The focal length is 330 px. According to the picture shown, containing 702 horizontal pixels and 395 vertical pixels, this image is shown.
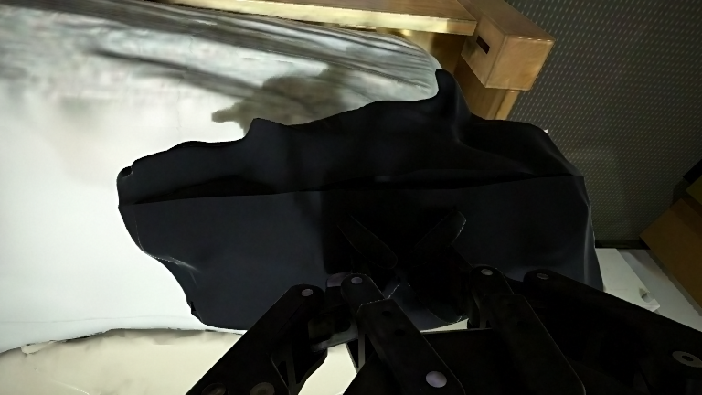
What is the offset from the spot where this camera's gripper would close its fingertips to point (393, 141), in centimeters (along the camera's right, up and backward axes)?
(-0.2, 6.2, -0.4)

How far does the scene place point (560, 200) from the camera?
175mm

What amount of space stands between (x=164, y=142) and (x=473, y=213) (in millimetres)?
248

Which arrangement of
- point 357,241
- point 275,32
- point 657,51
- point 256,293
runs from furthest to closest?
point 657,51, point 275,32, point 256,293, point 357,241

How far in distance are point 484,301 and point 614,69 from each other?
1.95 m

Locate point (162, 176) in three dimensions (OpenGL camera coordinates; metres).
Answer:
(-0.093, 0.011, -0.165)

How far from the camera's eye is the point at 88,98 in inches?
10.54

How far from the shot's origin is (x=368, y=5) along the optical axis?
435mm

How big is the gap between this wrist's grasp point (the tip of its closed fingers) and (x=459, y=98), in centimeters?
10.8

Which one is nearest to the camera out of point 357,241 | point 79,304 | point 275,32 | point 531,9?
point 357,241

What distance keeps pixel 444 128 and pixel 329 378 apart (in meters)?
0.42

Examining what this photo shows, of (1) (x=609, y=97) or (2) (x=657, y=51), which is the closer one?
(2) (x=657, y=51)

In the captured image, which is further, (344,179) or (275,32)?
(275,32)

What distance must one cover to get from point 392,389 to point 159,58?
32.1cm

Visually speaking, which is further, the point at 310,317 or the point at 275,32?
the point at 275,32

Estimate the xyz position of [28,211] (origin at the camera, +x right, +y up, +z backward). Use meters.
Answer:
(-0.294, -0.013, -0.305)

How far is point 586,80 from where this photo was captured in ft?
5.12

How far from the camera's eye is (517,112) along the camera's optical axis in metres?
1.66

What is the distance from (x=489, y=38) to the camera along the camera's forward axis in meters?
0.42

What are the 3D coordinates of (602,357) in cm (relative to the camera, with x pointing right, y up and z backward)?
(8.0, -5.1, -10.5)

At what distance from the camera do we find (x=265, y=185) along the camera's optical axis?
168 mm

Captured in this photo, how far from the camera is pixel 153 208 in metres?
0.16

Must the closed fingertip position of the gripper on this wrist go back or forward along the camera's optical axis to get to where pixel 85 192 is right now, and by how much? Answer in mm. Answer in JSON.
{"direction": "forward", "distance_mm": 124}

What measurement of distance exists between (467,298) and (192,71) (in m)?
0.28

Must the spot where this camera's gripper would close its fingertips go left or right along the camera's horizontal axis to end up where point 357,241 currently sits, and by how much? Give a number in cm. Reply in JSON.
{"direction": "left", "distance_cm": 2.1}

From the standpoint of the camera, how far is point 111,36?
282mm

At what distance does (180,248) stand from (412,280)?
10.9 centimetres
